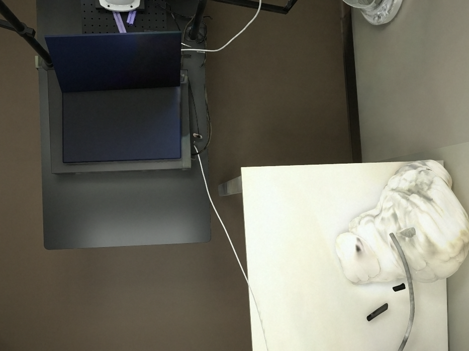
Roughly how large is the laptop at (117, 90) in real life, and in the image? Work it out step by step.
Actual span ≈ 43.3 cm
Endpoints: (115, 33), (120, 161)
Span in the image = √((120 − 115)² + (161 − 33)²) = 128 px
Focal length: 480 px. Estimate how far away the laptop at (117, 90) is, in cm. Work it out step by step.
Depth = focal length × actual span / span in the image = 480 × 43.3 / 128 = 162.4 cm
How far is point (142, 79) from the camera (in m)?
1.632
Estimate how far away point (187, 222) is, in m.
1.822
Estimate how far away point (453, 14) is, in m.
1.753
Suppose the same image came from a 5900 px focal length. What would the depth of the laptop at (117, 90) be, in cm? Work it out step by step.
Depth = focal length × actual span / span in the image = 5900 × 43.3 / 128 = 1995.9 cm
